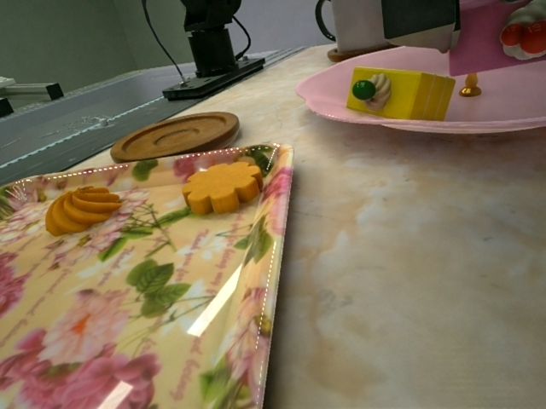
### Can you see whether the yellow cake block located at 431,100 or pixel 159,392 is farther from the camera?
the yellow cake block located at 431,100

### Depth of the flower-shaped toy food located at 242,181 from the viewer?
approximately 184 mm

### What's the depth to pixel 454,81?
approximately 211 mm

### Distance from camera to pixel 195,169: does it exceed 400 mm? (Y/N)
N

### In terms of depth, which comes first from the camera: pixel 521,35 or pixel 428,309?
pixel 428,309

